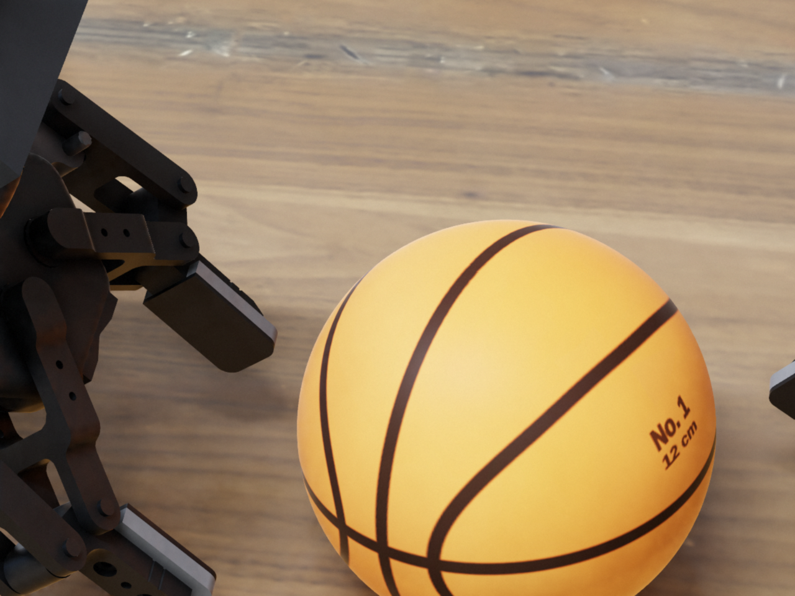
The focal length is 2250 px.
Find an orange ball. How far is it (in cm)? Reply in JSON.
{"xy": [523, 416], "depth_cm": 57.6}
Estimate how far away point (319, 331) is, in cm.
74.0
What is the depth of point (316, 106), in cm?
81.3
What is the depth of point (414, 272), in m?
0.604
